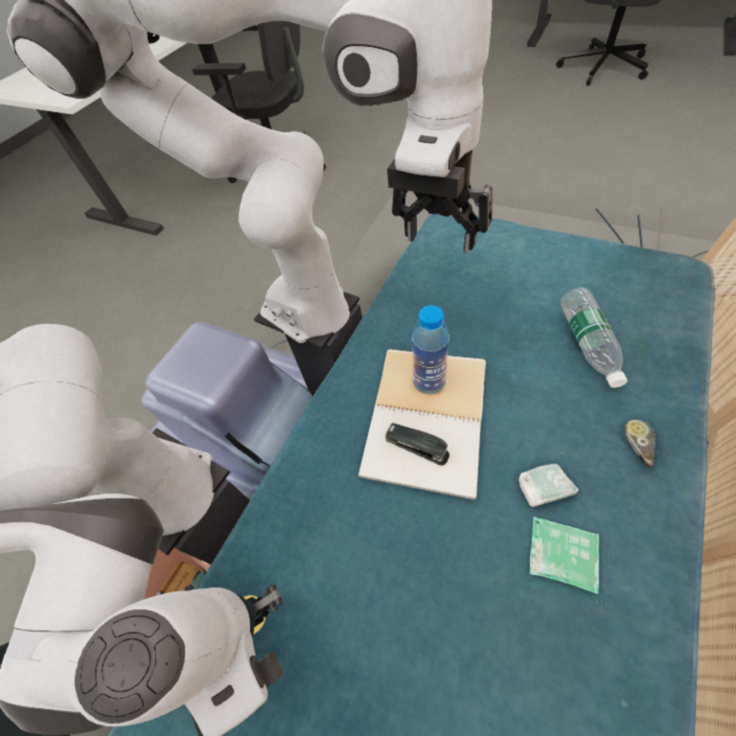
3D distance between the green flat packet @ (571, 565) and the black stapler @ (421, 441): 0.299 m
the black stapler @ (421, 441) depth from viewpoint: 0.741 m
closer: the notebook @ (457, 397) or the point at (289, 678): the point at (289, 678)
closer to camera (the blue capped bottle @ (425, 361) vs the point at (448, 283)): the blue capped bottle @ (425, 361)
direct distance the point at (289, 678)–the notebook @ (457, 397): 0.545 m
